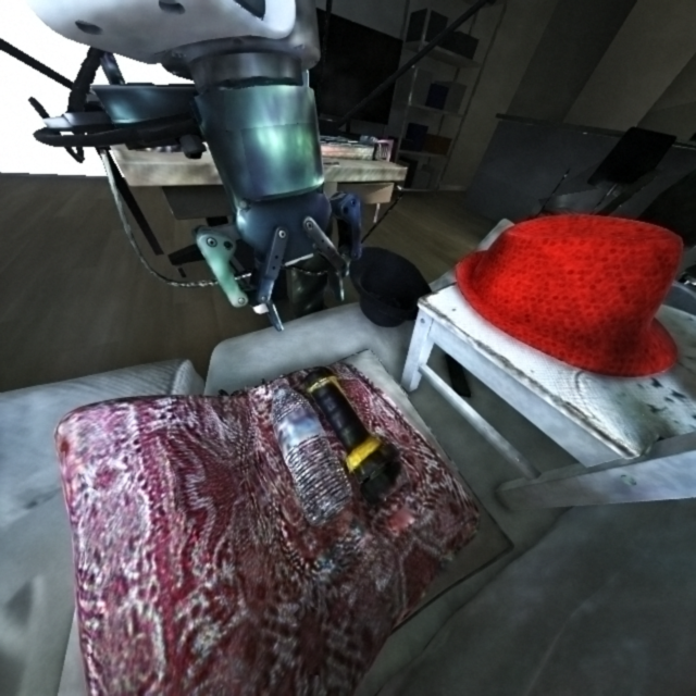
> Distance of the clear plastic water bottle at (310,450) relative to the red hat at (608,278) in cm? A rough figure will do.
My estimate is 37 cm.
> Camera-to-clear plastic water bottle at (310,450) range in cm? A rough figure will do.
26 cm or so.
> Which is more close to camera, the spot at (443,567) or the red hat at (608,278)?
The nearer one is the red hat at (608,278).
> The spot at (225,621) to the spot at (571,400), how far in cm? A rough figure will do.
Around 36 cm, point to point.
